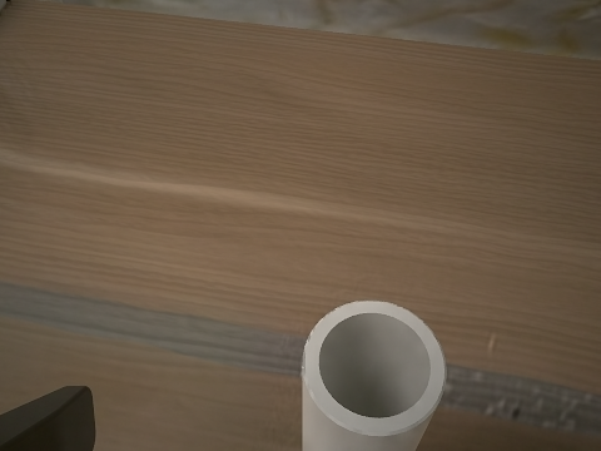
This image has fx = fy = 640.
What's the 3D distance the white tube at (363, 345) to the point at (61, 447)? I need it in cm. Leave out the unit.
6.4

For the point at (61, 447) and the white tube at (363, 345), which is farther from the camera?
white tube at (363, 345)

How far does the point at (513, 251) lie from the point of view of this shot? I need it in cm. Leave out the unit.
36.1

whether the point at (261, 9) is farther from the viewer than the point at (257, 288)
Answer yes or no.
yes

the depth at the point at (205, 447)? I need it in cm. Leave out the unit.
30.1

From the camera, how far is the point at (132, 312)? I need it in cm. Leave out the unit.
34.7

